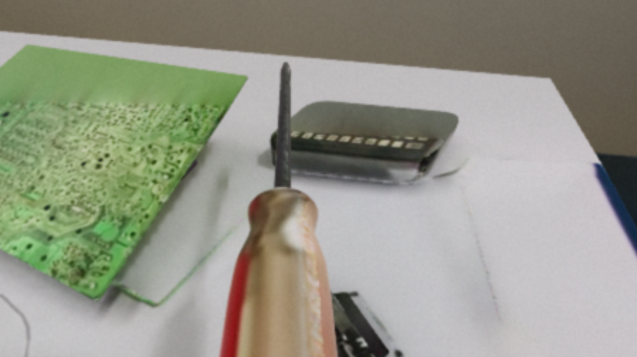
(1) the camera and the large light green circuit board @ (x=39, y=182) less than 0.13 m apart?
Solution: no
(2) the camera and the point at (x=60, y=17) less than 0.49 m apart?
Solution: no
(3) the camera and the point at (x=380, y=47) less than 0.7 m apart?
Solution: no
(4) the camera and the point at (x=291, y=275) less than 0.029 m apart?
Solution: no
(5) the camera and the point at (x=233, y=17) less than 2 m apart?
Solution: yes
